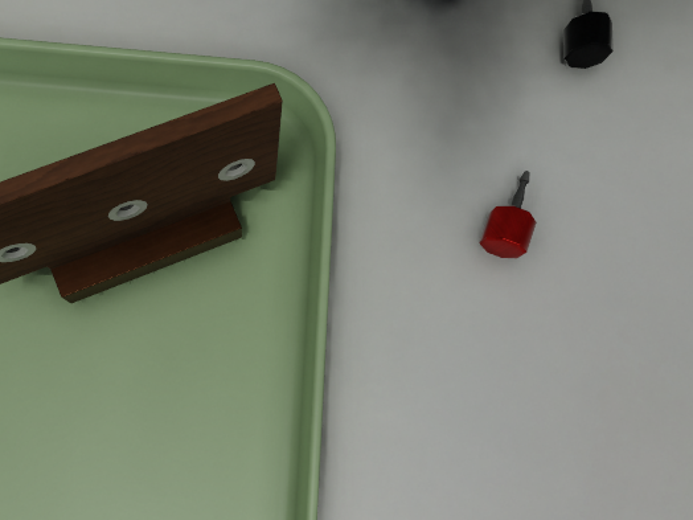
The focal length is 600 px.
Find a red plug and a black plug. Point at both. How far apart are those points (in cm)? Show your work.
Red plug: pixel (512, 222), depth ≈ 22.6 cm
Black plug: pixel (591, 40), depth ≈ 23.8 cm
Gap across the image ≈ 8.4 cm
Depth gap = 23.8 - 22.6 = 1.2 cm
Straight-line distance = √(gap across the image² + depth gap²) = √(8.4² + 1.2²) = 8.5 cm
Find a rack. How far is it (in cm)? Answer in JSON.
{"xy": [113, 192], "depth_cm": 17.8}
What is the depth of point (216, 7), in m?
0.250
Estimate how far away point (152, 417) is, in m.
0.224
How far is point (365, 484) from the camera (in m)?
0.228
